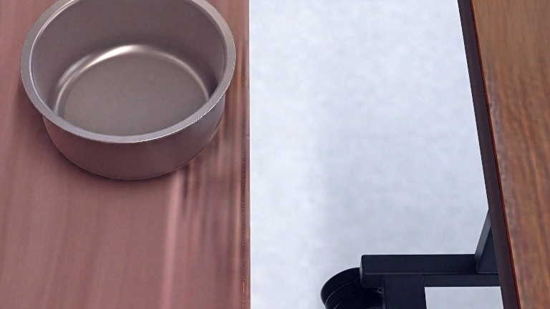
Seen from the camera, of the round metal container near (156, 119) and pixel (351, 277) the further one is pixel (351, 277).
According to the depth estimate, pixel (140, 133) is 0.736 meters from the camera.
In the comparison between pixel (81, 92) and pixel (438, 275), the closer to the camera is pixel (81, 92).
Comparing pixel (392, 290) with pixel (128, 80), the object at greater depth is pixel (392, 290).
